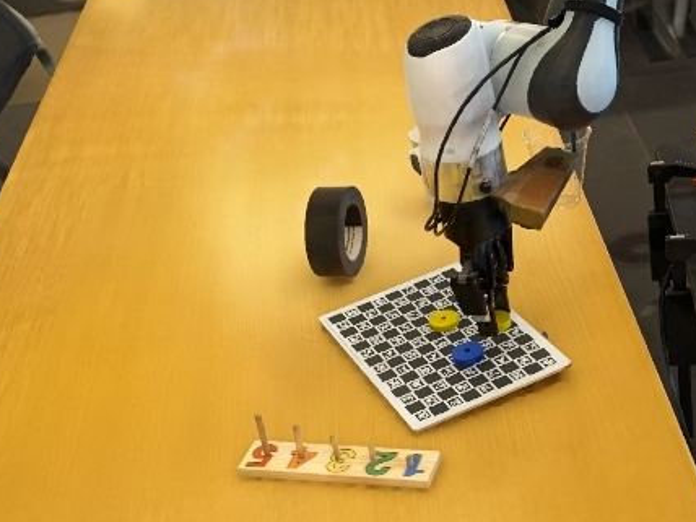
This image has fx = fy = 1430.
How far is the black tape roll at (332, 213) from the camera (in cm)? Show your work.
True span: about 12.2 cm
Edges: (335, 185), (335, 278)
Apparent span = 278 - 185 = 93 px
Distance from the camera = focal length * true span / apparent span = 1430 * 12.2 / 93 = 187.6 cm
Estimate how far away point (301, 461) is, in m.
1.545
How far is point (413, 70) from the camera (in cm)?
144.7
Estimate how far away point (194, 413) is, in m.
1.678
